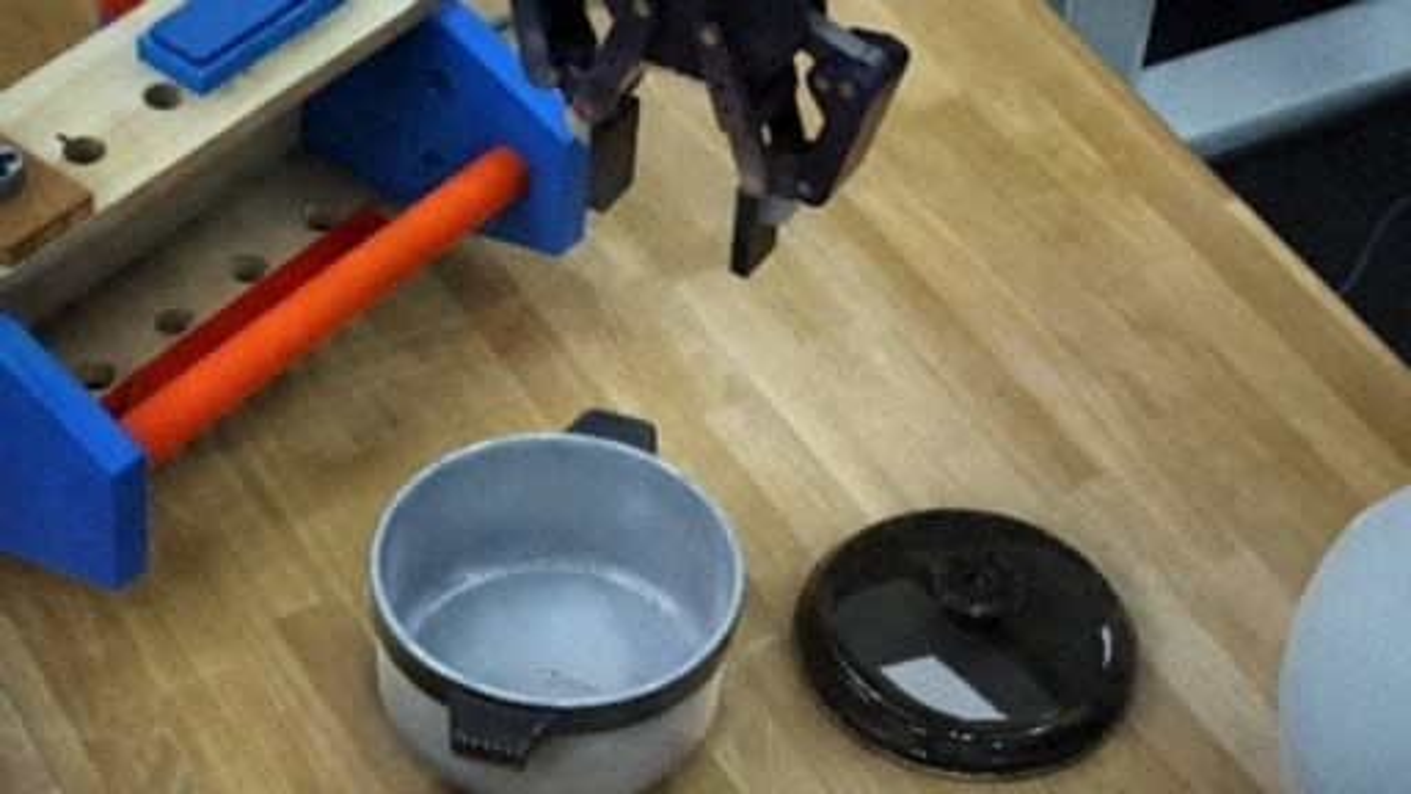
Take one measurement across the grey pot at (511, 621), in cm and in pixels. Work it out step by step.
Actual span ≈ 12.6 cm
Edges: (369, 601), (741, 601)
Apparent span = 741 - 369 = 372 px
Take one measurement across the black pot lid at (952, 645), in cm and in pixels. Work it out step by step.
Actual span ≈ 12.2 cm
Edges: (791, 645), (1140, 645)
Apparent span = 1140 - 791 = 349 px
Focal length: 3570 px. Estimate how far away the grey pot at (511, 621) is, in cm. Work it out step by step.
Depth = focal length × actual span / apparent span = 3570 × 12.6 / 372 = 120.9 cm
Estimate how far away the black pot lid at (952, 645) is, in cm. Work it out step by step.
Depth = focal length × actual span / apparent span = 3570 × 12.2 / 349 = 124.8 cm
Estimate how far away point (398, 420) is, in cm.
131.9
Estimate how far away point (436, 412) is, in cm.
132.4
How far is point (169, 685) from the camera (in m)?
1.219
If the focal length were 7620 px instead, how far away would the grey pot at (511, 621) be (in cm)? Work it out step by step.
Depth = focal length × actual span / apparent span = 7620 × 12.6 / 372 = 258.1 cm
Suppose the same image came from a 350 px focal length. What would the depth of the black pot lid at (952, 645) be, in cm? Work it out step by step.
Depth = focal length × actual span / apparent span = 350 × 12.2 / 349 = 12.2 cm
